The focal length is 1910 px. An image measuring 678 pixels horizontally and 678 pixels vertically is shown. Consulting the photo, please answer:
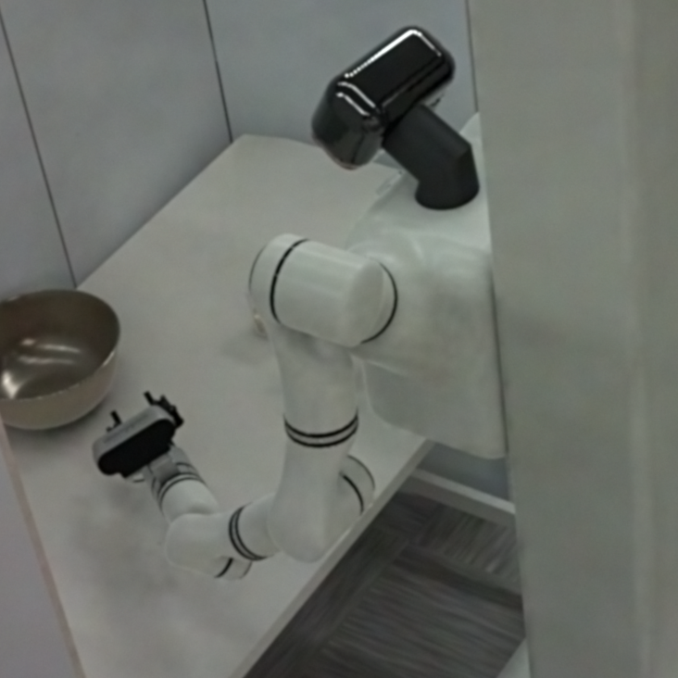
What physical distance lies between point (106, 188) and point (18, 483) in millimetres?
1371

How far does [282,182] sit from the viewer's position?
2.789 m

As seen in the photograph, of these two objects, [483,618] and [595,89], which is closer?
[595,89]

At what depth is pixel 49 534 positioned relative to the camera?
7.531 ft

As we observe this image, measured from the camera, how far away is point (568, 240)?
5.584 ft

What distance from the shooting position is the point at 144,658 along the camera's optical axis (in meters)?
2.129

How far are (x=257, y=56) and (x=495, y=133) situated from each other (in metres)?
1.171

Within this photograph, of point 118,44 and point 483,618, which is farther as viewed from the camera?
point 483,618

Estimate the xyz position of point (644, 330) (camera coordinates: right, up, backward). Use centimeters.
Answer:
(27.7, 0.8, -173.6)

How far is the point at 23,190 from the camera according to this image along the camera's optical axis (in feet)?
8.232

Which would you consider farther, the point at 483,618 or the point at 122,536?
the point at 483,618

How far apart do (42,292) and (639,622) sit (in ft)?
3.115

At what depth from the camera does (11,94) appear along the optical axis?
243.6 centimetres

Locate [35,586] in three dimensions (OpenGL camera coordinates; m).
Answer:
(-0.225, -0.184, -1.410)

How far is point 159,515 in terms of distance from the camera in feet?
7.539

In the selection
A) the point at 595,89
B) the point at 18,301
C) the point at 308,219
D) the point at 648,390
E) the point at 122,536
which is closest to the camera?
the point at 595,89

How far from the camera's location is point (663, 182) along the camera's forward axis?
167.3 centimetres

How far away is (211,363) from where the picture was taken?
98.43 inches

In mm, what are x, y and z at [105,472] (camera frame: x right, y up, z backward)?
(-257, -147, -2089)

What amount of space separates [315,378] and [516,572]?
147.1 cm

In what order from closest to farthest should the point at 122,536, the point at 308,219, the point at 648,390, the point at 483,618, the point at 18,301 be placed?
the point at 648,390, the point at 122,536, the point at 18,301, the point at 308,219, the point at 483,618

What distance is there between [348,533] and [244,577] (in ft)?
0.440

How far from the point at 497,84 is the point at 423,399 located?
1.393ft
